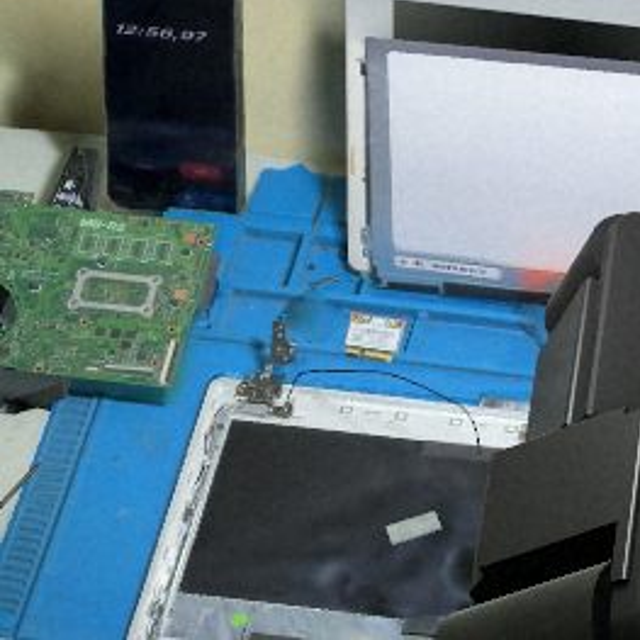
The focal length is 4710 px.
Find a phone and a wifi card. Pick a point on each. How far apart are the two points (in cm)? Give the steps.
Phone: pixel (203, 159), depth ≈ 262.5 cm
Wifi card: pixel (358, 334), depth ≈ 257.3 cm
Offset across the image ≈ 13.2 cm
Depth offset = 262.5 − 257.3 = 5.2 cm
Distance = √(offset across the image² + depth offset²) = √(13.2² + 5.2²) = 14.2 cm
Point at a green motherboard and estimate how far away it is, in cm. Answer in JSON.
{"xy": [115, 307], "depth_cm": 256.6}
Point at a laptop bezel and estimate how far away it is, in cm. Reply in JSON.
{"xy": [609, 6], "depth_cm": 247.8}
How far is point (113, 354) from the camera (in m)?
2.550
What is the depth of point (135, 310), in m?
2.564
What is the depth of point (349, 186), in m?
2.570
